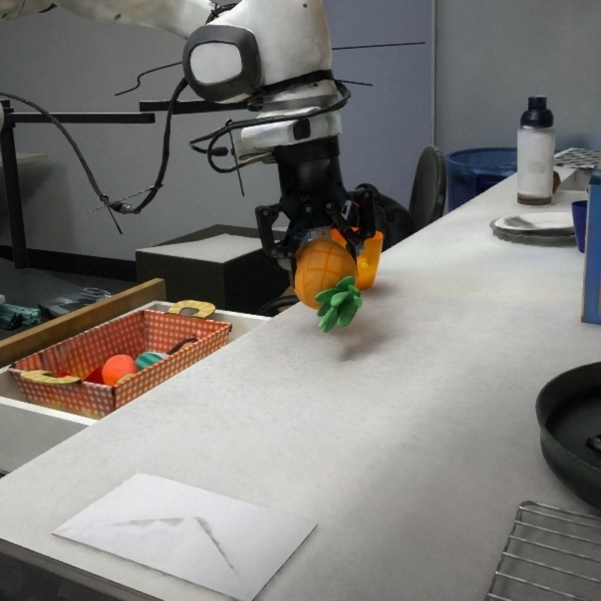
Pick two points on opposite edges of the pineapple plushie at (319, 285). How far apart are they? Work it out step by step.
True size ≈ 7.8 cm
Endpoints: (300, 299), (354, 262)
Apparent size = √((354 - 300)² + (299 - 262)²) = 65 px
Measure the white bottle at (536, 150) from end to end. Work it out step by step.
True size ≈ 23.3 cm
Endpoints: (536, 95), (536, 205)
Apparent size = 205 - 95 = 110 px
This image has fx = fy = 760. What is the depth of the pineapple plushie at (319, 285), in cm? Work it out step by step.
Depth = focal length · true size / apparent size = 760 · 7.8 / 65 = 91.2 cm
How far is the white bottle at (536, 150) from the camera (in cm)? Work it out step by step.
Depth = focal length · true size / apparent size = 760 · 23.3 / 110 = 161.0 cm
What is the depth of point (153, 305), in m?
1.274
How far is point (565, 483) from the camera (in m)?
0.571
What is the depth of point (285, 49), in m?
0.834
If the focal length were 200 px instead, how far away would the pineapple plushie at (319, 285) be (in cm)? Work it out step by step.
Depth = focal length · true size / apparent size = 200 · 7.8 / 65 = 24.0 cm
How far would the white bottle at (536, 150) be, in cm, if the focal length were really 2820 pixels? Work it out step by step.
Depth = focal length · true size / apparent size = 2820 · 23.3 / 110 = 597.3 cm
